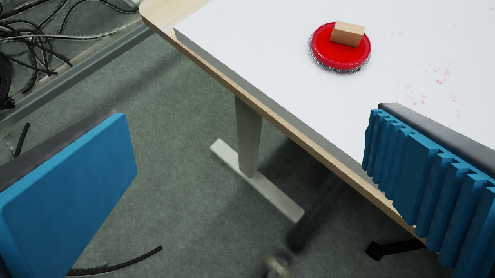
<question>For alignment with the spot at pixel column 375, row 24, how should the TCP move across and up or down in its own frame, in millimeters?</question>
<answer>Aligning the claw with the spot at pixel column 375, row 24 in the gripper's frame takes 185mm to the right and 34mm up.</answer>
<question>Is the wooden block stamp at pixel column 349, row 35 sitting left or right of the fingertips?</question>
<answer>I'm going with right.</answer>
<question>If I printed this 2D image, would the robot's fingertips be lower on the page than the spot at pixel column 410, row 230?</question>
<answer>Nope.</answer>
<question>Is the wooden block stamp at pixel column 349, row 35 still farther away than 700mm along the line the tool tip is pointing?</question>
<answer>Nope</answer>
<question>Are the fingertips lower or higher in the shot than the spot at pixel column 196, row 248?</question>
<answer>The fingertips are higher in the shot.</answer>
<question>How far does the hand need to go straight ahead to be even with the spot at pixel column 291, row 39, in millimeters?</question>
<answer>Around 311mm to go.</answer>
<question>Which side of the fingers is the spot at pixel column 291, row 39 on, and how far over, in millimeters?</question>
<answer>Roughly 64mm to the right for the spot at pixel column 291, row 39.</answer>
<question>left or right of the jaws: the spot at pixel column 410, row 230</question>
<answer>The answer is right.</answer>
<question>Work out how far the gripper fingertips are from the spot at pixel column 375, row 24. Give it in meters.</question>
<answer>About 0.38m.</answer>
